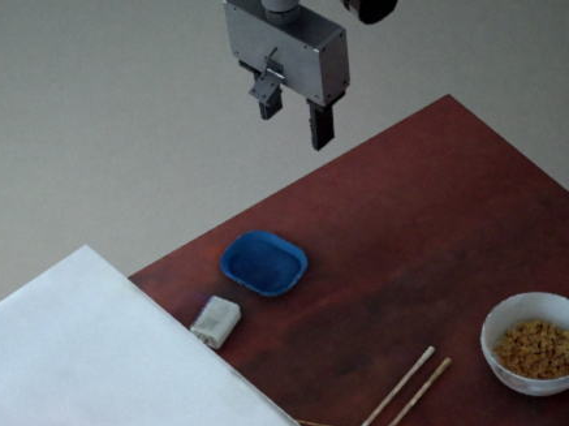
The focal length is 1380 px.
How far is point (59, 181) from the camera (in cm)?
286.8
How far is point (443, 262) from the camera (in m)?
1.65
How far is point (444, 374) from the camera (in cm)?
154.7
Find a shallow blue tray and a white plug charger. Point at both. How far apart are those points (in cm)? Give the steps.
Shallow blue tray: pixel (257, 253), depth ≈ 169.2 cm
White plug charger: pixel (223, 321), depth ≈ 161.0 cm
Difference across the image ≈ 9.4 cm
Depth difference = 169.2 - 161.0 = 8.2 cm
Straight-line distance = √(difference across the image² + depth difference²) = √(9.4² + 8.2²) = 12.5 cm
